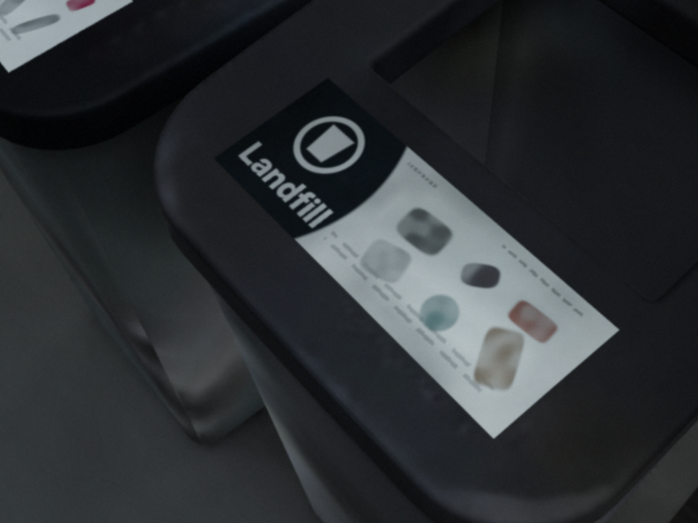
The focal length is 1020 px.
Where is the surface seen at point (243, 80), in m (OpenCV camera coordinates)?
(-0.054, -0.092, 0.521)

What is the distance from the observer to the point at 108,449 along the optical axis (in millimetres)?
981

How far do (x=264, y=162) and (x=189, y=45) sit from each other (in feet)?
0.30

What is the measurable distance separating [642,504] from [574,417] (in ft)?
1.83

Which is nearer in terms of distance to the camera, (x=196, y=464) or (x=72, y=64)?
(x=72, y=64)

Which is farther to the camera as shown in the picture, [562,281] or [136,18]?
[136,18]

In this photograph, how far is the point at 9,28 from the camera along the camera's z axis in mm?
551

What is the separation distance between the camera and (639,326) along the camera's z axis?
44.0 centimetres

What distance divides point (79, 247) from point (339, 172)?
24.7cm

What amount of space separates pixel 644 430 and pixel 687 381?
30mm

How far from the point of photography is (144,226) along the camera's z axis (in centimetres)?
63.8

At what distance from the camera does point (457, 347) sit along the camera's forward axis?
0.44m

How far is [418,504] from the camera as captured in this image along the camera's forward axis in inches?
16.81

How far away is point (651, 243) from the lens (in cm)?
68.2

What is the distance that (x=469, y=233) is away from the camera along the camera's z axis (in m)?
0.47

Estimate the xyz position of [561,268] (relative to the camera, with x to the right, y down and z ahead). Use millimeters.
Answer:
(94, 3, 455)

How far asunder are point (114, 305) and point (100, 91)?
241mm

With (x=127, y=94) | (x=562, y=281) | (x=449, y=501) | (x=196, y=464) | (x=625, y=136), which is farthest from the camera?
(x=196, y=464)

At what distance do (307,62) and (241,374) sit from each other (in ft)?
1.42

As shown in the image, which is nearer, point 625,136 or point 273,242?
point 273,242

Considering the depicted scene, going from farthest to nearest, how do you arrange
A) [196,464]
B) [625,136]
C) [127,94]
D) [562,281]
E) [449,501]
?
[196,464] → [625,136] → [127,94] → [562,281] → [449,501]

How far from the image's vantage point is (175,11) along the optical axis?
0.55m

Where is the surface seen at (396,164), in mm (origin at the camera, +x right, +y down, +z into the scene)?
(22, -46, 488)
